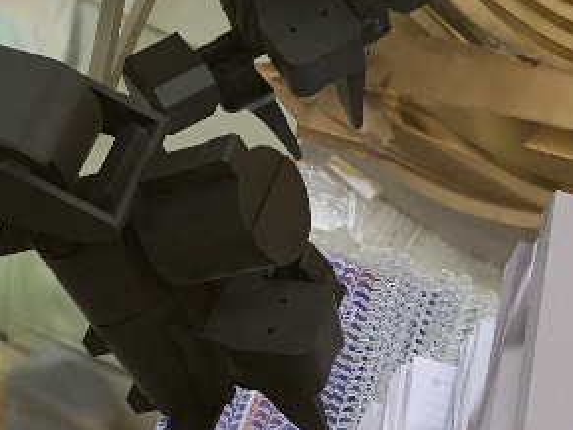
Please determine whether pixel 225,252 is closer to the camera than pixel 268,50. Write 1 for yes and 0 for no.
1
Give me the depth of pixel 528,123.
I'd say 2.54 m.
which is nearer, pixel 137,387 or pixel 236,98
Pretty sure it's pixel 137,387.
Does the gap between the lens and pixel 316,78 exceed 4.7 m? Write 1 for yes and 0 for no.
0
What's the depth of pixel 46,133 in this frame?
Pixel 46,133 sits about 1.85 m away.
